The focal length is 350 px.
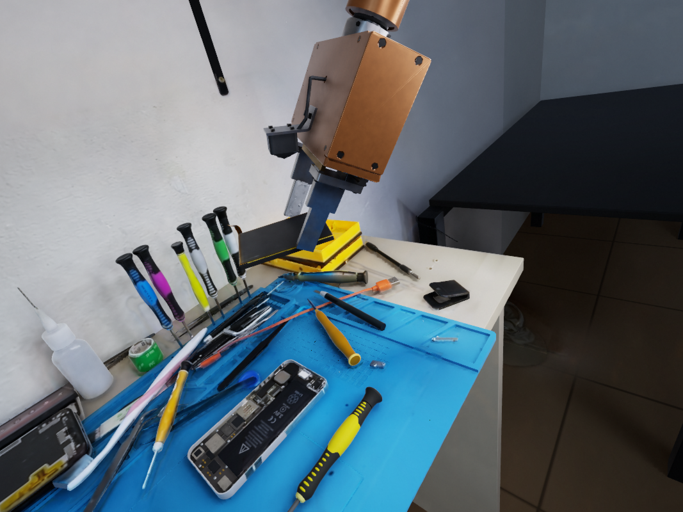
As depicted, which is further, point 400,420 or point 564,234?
point 564,234

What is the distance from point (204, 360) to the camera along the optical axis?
38.0 cm

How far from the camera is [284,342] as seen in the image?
0.39 m

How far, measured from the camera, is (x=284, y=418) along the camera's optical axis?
297 mm

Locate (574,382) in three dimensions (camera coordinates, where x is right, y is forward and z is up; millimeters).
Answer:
(713, 1125, -389)

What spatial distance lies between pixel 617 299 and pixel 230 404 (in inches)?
61.52

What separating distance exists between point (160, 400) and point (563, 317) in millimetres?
1441

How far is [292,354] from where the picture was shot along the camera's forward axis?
0.37 metres

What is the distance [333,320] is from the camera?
408mm

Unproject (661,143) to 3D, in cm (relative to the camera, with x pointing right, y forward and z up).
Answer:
(82.2, 95.9, 29.1)

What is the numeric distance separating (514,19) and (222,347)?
162.8 cm

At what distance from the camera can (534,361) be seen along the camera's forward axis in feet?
3.98

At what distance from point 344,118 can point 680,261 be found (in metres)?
1.88

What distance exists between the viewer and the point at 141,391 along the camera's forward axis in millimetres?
366

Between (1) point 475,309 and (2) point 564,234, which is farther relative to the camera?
(2) point 564,234

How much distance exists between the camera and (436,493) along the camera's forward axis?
80.8 cm

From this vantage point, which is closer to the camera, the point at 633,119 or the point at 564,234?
the point at 633,119
